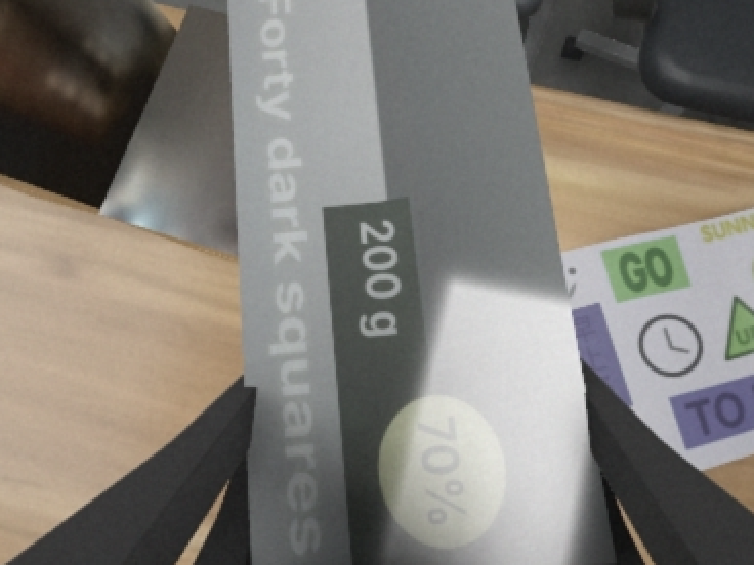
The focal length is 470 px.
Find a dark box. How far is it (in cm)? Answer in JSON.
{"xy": [369, 66], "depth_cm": 10.1}
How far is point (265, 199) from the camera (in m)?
0.10
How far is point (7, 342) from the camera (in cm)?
27.2
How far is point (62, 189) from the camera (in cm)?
18.9
